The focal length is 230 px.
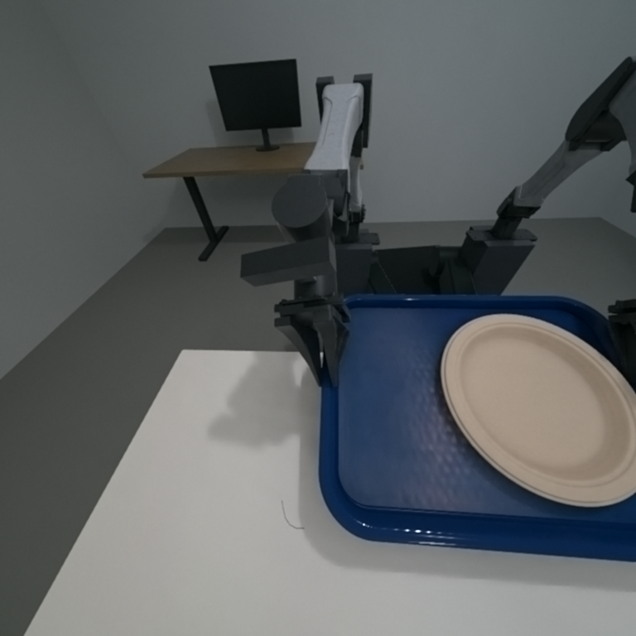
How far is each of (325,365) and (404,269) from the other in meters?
0.908

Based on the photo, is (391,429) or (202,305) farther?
(202,305)

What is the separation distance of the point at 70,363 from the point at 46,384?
147 millimetres

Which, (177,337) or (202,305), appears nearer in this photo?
(177,337)

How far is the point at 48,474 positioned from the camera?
3.346 feet

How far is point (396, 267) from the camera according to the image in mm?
1102

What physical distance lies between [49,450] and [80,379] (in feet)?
1.268

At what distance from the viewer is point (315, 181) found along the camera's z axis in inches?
9.24

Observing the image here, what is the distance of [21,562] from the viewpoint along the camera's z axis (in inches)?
32.76

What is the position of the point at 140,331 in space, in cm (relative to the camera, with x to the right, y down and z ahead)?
(-121.0, 9.3, 157.7)

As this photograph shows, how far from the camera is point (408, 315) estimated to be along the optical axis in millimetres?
375

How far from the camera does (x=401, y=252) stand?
1189 mm

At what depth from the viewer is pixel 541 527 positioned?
240mm

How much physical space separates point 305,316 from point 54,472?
1539mm

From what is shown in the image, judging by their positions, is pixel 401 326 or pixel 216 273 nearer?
pixel 401 326

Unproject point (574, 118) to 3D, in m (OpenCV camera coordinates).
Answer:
(0.499, -0.388, 0.451)

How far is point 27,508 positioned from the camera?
93.9 centimetres
